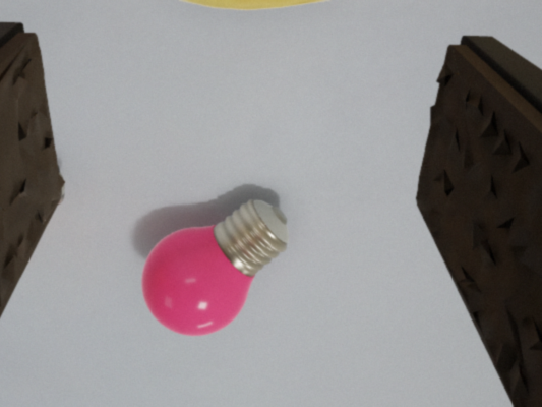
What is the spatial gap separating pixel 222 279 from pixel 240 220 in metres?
0.023

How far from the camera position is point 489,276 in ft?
0.208

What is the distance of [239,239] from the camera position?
221 millimetres

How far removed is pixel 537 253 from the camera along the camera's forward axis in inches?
2.10

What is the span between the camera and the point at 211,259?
0.220m

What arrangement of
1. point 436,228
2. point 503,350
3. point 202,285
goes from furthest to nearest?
point 202,285
point 436,228
point 503,350

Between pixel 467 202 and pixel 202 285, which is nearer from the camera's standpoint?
pixel 467 202

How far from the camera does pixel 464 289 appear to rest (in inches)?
2.77

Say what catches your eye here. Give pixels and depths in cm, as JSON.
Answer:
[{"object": "pink light bulb", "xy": [203, 260], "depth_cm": 22.0}]

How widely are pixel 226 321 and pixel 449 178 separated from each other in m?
0.164

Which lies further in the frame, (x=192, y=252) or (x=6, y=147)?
(x=192, y=252)

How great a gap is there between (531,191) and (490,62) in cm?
2.2

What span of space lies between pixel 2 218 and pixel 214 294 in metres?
0.159

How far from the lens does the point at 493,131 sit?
0.207 ft

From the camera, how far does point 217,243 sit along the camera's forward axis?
22.3 centimetres

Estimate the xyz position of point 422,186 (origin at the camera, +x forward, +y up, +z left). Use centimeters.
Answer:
(8.6, 0.2, -2.2)

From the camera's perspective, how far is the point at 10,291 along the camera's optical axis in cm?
6.8

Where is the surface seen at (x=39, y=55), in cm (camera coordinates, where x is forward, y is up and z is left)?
(7.4, 1.9, 3.0)
